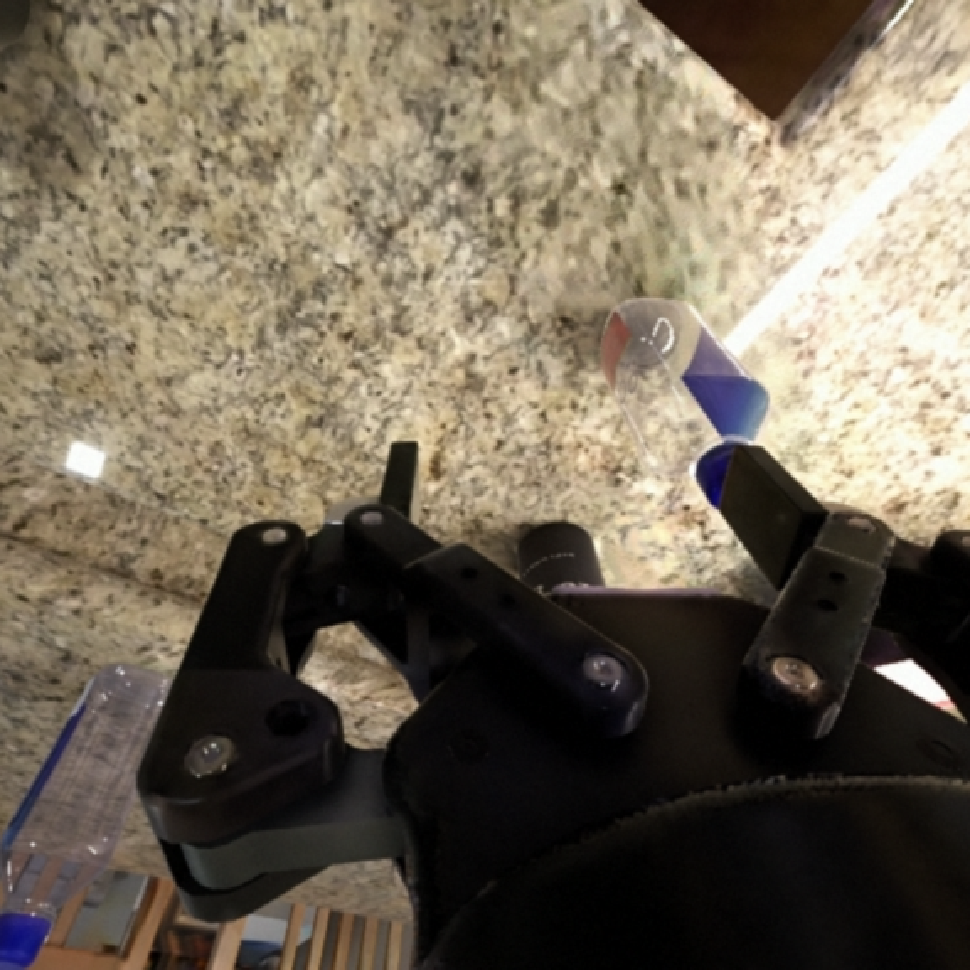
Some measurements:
- Give the along-axis distance from the fingertip plane to the spot at pixel (869, 24).
[A] 10 in [B] 14 in
- [A] 10 in
- Give the along-axis distance from the fingertip plane to the spot at pixel (965, 162).
[A] 5 in [B] 9 in
- [B] 9 in
- Give the along-axis distance from the fingertip plane to the spot at pixel (46, 282).
[A] 10 in [B] 3 in [C] 4 in [D] 6 in
- [A] 10 in
- The spot at pixel (46, 282): left or right of the hand?
[A] left [B] right
- [A] left
- What's the offset between my fingertips and the water bottle @ (56, 854), per axis of my own frame?
[A] left: 11 in, up: 11 in, forward: 2 in [B] left: 11 in, down: 11 in, forward: 2 in [C] right: 11 in, down: 11 in, forward: 2 in [D] right: 11 in, up: 11 in, forward: 2 in
- [B] left: 11 in, down: 11 in, forward: 2 in
- Looking at the wrist camera feed, what's the up/down separation between the spot at pixel (965, 162) and the gripper's pointing line?
[A] down: 3 in [B] up: 3 in
- [B] up: 3 in
